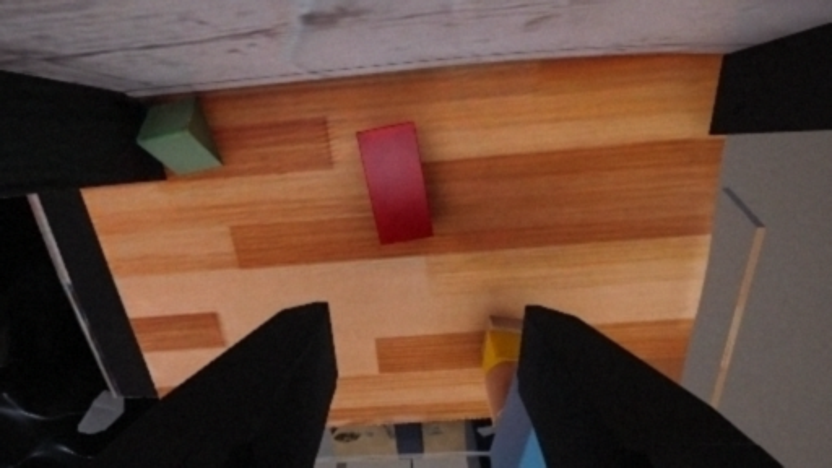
Advance the TCP 60 millimeters along its approach direction: would it remain short of the green triangular block seen at <177, 124>?
Answer:
yes
Advance the TCP 60 millimeters along its approach direction: would it remain short of the red arch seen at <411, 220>?
Answer:
yes
Advance the TCP 210 millimeters along its approach direction: would it remain short of the spot at <524, 281>?
Answer:
no
